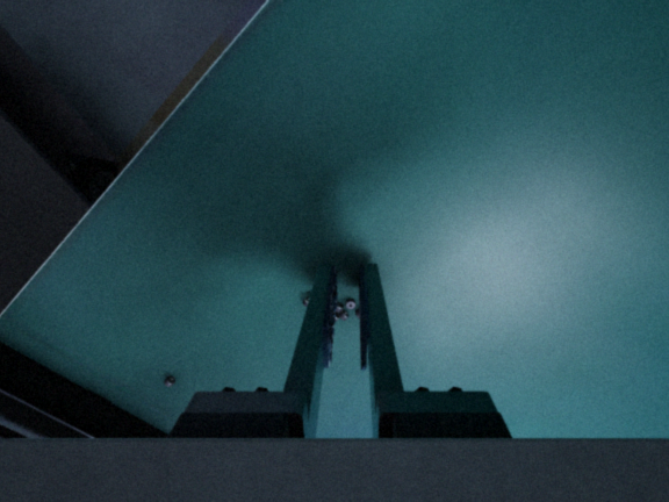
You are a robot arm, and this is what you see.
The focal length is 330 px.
Could you check which is nearer to the camera, the spot at 475,172 or the spot at 353,406? Closer: the spot at 475,172
Could you check which is nearer to the camera, the spot at 86,24 or the spot at 200,87? Closer: the spot at 200,87
Could you check which is nearer to the camera, the spot at 457,357 or the spot at 539,71? Closer: the spot at 539,71
Checking: how far is the spot at 666,210 from my camera right now? I need it in inches. Estimated at 5.9 inches.
